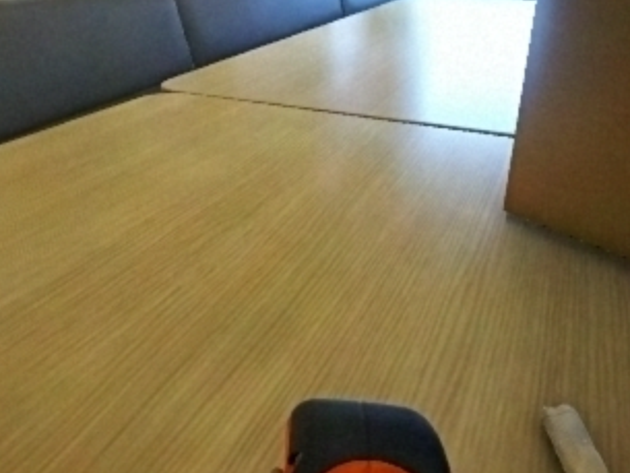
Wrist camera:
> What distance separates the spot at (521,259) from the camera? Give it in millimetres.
384
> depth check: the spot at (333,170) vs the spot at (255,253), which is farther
spot at (333,170)
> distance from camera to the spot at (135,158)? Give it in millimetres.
548
